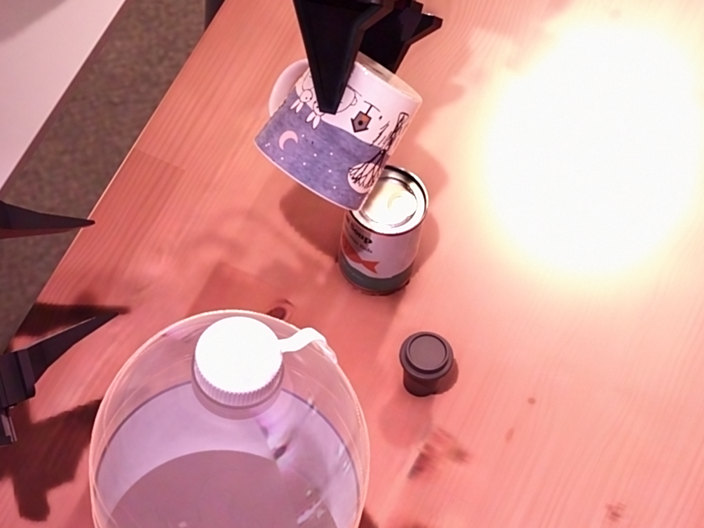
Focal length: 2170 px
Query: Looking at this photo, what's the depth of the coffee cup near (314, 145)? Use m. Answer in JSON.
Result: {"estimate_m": 1.34}
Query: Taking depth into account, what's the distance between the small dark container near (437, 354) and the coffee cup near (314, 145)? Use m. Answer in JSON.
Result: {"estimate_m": 0.19}
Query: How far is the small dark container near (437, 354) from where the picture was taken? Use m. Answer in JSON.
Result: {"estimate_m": 1.44}
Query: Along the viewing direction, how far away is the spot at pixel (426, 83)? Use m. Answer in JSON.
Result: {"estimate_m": 1.61}
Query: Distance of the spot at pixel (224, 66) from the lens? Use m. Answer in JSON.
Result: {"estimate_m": 1.60}
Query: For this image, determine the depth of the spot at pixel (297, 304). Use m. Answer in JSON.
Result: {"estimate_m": 1.50}
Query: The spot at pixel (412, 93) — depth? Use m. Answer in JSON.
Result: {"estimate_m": 1.37}
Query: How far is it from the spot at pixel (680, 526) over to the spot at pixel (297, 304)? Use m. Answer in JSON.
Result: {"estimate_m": 0.30}
